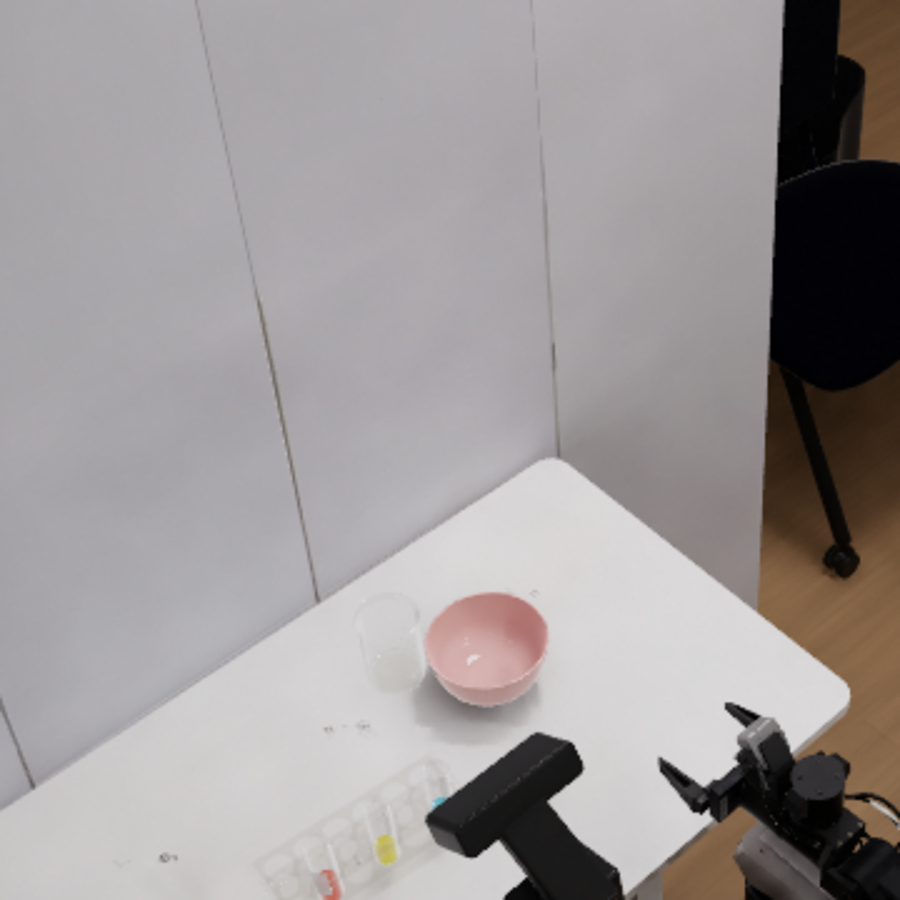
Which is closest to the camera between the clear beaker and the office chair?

The clear beaker

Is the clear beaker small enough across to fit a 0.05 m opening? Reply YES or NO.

NO

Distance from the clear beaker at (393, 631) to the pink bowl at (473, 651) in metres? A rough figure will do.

0.1 m

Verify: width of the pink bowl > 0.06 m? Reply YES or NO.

YES

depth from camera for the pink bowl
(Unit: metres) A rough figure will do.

2.4 m

